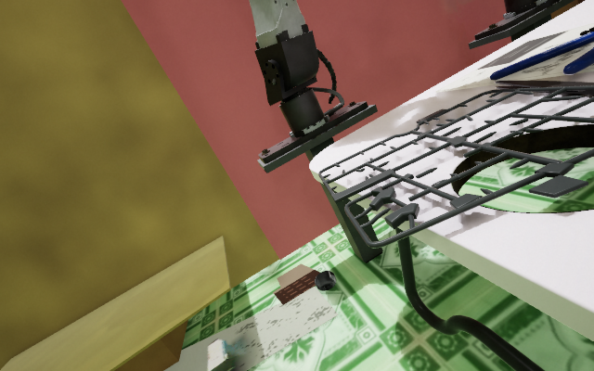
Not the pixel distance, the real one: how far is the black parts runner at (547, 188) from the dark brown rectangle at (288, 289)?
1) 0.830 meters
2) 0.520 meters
2
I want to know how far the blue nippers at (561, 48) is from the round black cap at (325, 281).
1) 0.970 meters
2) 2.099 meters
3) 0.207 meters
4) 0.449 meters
4
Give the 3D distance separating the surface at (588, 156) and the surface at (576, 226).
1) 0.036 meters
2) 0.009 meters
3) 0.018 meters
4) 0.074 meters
1
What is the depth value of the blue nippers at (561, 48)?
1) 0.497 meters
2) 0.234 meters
2
